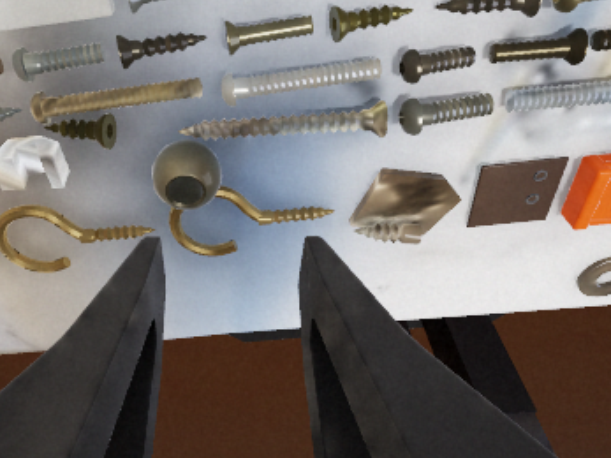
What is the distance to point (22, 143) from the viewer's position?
4.50 inches

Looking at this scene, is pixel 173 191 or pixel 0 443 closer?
pixel 0 443

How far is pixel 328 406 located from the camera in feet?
0.275

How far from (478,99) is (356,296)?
7.3cm

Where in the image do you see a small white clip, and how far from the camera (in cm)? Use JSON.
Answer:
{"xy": [23, 155], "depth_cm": 11.5}

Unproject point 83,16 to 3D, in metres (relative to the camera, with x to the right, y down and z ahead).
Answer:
(-0.046, -0.044, 0.097)

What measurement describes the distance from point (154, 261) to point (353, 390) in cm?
3.8

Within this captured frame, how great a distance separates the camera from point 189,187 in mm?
127

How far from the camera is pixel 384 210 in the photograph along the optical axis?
14.6 cm

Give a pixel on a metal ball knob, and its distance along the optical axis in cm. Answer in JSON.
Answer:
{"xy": [194, 182], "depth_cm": 12.8}

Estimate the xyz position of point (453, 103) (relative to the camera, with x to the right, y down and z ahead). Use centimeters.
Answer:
(3.4, -3.0, 12.4)

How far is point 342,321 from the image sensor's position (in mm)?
67

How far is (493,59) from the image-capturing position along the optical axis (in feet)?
0.387

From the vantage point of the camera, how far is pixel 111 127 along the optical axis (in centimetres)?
11.6

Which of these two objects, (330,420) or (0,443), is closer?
(0,443)

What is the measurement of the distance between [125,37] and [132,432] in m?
0.079

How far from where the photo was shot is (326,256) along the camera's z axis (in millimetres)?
84

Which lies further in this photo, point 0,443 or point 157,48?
point 157,48

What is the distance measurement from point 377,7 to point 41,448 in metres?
0.101
